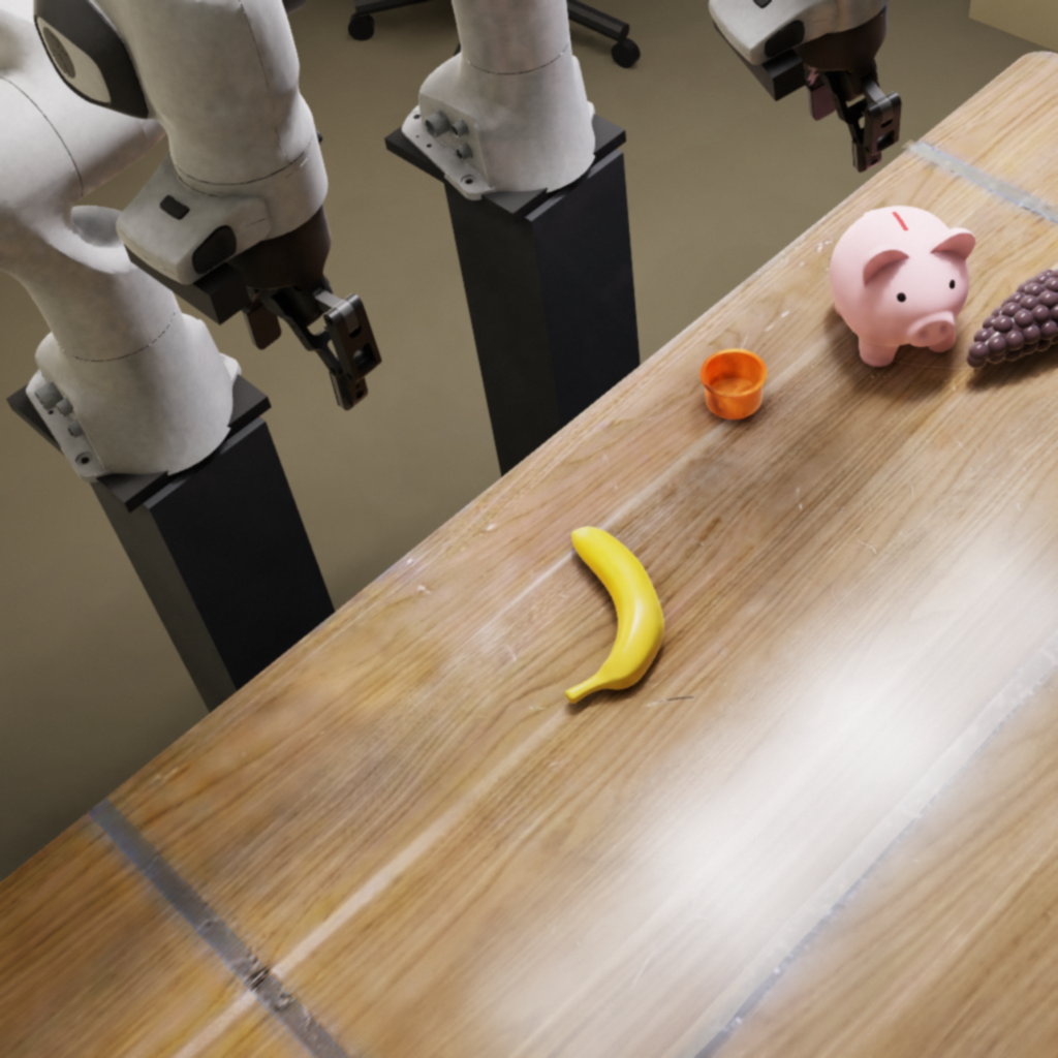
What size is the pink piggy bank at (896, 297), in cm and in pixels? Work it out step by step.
Real span: about 14.3 cm
Edge pixels: (887, 364), (909, 206)
Span in the image = sqrt((909 - 887)^2 + (364 - 206)^2) = 160 px
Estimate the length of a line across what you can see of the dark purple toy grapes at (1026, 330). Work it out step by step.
Real span: about 5.8 cm
Edge pixels: (1001, 304), (1045, 350)
Span in the image = sqrt((1045 - 1001)^2 + (350 - 304)^2) = 64 px
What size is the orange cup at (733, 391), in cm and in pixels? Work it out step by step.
Real span: about 6.5 cm
Edge pixels: (733, 348), (733, 419)
Span in the image = 419 - 348 = 71 px
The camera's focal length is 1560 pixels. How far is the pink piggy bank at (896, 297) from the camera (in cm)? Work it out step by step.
Distance = focal length * real span / span in the image = 1560 * 14.3 / 160 = 139.4 cm
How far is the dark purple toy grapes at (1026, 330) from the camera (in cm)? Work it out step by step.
Distance = focal length * real span / span in the image = 1560 * 5.8 / 64 = 141.4 cm
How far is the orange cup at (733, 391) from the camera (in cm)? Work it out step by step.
Distance = focal length * real span / span in the image = 1560 * 6.5 / 71 = 142.8 cm
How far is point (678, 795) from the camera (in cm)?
119.3
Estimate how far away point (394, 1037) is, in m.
1.10
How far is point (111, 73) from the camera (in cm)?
89.1
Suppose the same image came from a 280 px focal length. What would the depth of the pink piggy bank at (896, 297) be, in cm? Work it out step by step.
Distance = focal length * real span / span in the image = 280 * 14.3 / 160 = 25.0 cm
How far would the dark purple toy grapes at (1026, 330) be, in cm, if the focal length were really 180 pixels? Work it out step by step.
Distance = focal length * real span / span in the image = 180 * 5.8 / 64 = 16.3 cm
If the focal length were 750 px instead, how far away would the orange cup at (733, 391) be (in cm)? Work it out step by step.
Distance = focal length * real span / span in the image = 750 * 6.5 / 71 = 68.7 cm
